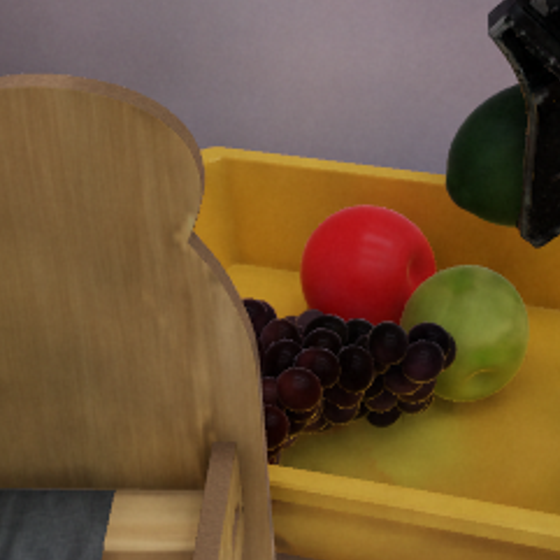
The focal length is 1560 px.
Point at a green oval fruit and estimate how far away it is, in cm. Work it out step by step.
Position in the image: (498, 161)
Edge pixels: (480, 217), (491, 95)
Apparent size = sqrt((491 - 480)^2 + (217 - 95)^2) = 122 px
True size ≈ 5.5 cm
Depth = focal length * true size / apparent size = 1560 * 5.5 / 122 = 70.3 cm
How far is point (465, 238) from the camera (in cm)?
85.6
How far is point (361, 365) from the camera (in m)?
0.699
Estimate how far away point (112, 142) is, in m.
0.548
